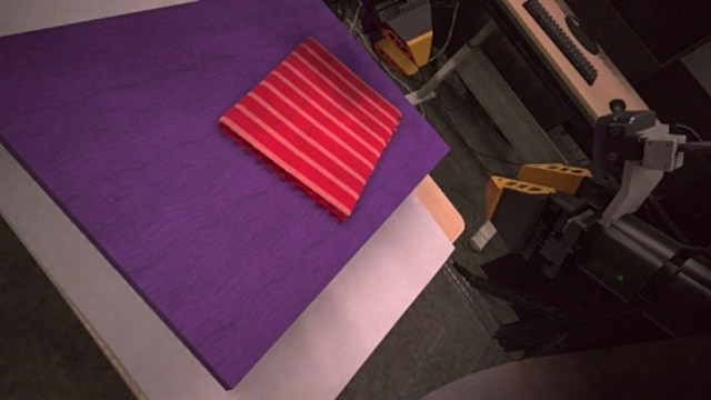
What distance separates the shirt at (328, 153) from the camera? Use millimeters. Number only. 451
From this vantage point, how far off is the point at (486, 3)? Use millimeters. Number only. 1076
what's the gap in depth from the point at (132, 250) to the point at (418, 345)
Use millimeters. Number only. 1026
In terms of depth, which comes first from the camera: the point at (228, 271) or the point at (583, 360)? point at (583, 360)
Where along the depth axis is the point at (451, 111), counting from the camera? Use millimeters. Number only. 2158
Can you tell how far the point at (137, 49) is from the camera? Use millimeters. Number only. 398
